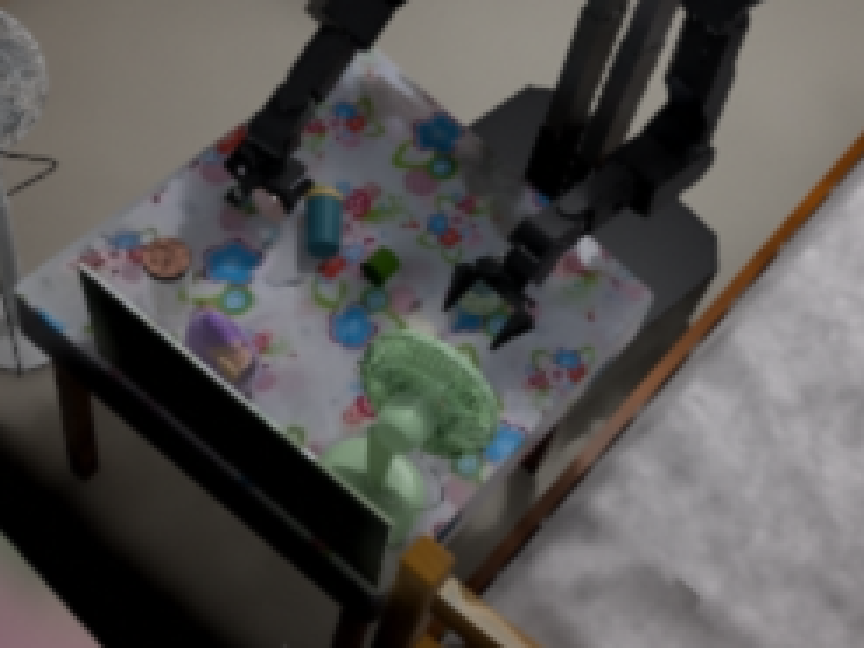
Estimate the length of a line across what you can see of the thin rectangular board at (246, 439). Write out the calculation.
Actual size ~ 58.0 cm
Opposite edges: (87, 307), (386, 556)
Size in the image = sqrt((386 - 87)**2 + (556 - 307)**2) = 389 px
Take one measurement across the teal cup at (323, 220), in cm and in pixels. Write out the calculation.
Actual size ~ 11.7 cm
Opposite edges: (323, 189), (323, 258)
Size in the image = 258 - 189 = 69 px
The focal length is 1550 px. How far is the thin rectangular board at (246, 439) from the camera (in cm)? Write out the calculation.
Distance from the camera = focal length * actual size / size in the image = 1550 * 58.0 / 389 = 231.1 cm
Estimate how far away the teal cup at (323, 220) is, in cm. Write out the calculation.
Distance from the camera = focal length * actual size / size in the image = 1550 * 11.7 / 69 = 262.8 cm
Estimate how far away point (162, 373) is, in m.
2.274
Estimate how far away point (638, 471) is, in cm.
279.0
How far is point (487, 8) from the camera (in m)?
3.882
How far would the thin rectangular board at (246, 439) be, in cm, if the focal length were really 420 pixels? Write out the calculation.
Distance from the camera = focal length * actual size / size in the image = 420 * 58.0 / 389 = 62.6 cm
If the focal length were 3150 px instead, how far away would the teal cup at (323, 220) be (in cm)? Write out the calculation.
Distance from the camera = focal length * actual size / size in the image = 3150 * 11.7 / 69 = 534.1 cm
